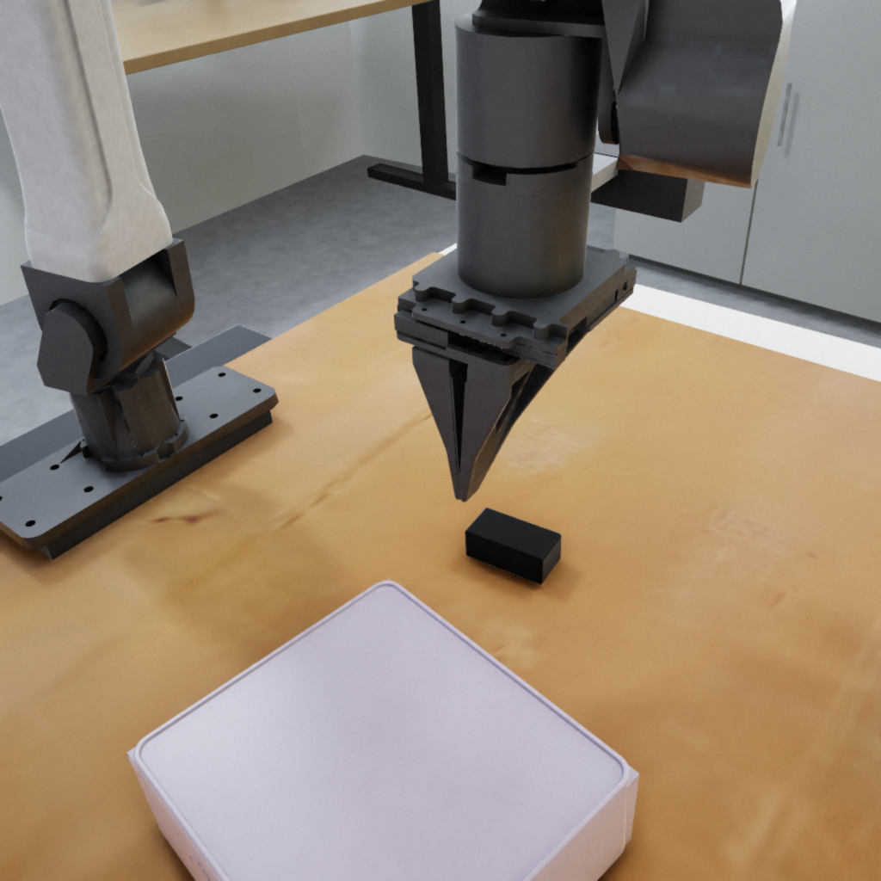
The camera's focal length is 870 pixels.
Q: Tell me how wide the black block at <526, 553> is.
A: My estimate is 3.0 cm.
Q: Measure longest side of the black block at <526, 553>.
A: around 5.4 cm
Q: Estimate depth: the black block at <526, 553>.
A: It's about 48.5 cm away.
